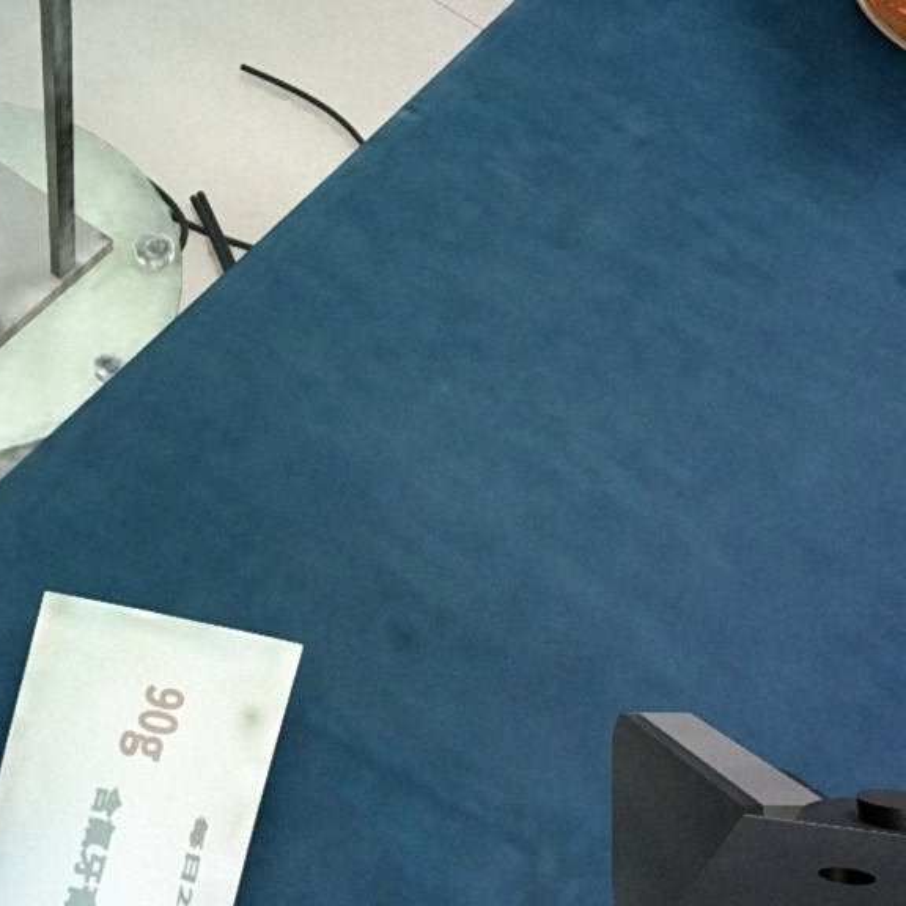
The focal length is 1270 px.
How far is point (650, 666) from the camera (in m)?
0.269
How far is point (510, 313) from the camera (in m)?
0.314
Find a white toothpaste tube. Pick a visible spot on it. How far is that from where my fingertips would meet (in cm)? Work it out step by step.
Where the fingertips would meet: at (290, 814), depth ≈ 12.9 cm
White toothpaste tube: at (161, 760), depth ≈ 23.5 cm
Forward = object depth - fingertip depth = 23.5 - 12.9 = 10.6 cm
Right of the fingertips ≈ -2.5 cm
Down from the fingertips ≈ 2.0 cm
Distance = sqrt(forward^2 + right^2 + down^2) = sqrt(10.6^2 + (-2.5)^2 + 2.0^2) = 11.1 cm
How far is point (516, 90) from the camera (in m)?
0.357
